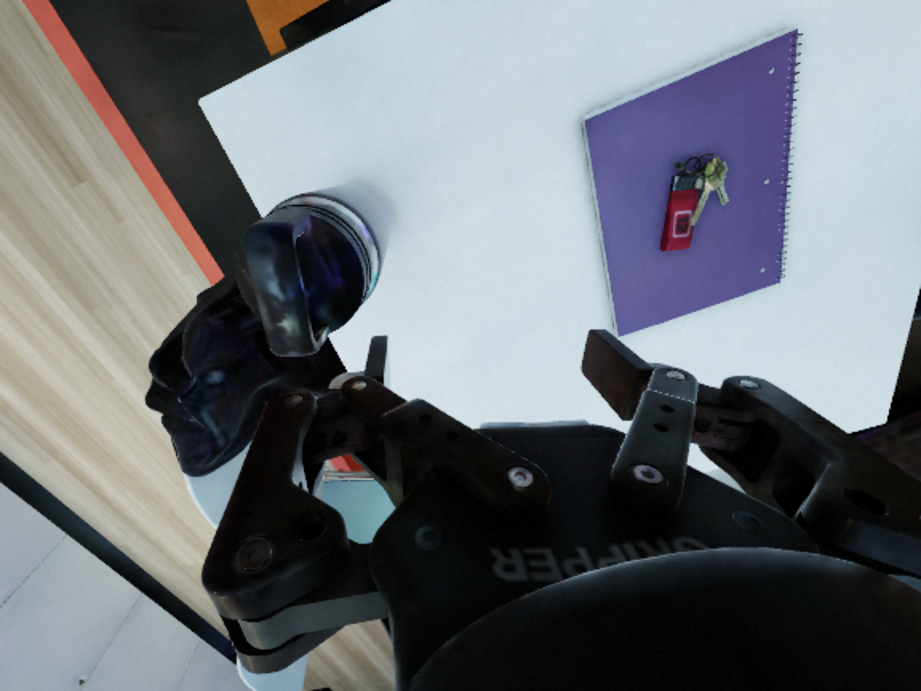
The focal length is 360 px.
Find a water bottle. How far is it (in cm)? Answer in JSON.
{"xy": [365, 226], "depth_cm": 23.3}
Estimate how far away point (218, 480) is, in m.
0.557
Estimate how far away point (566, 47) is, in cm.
35.2
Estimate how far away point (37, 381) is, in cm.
135.0
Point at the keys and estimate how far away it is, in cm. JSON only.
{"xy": [715, 173], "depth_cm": 38.6}
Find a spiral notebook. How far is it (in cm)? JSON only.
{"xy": [675, 117], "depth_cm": 36.8}
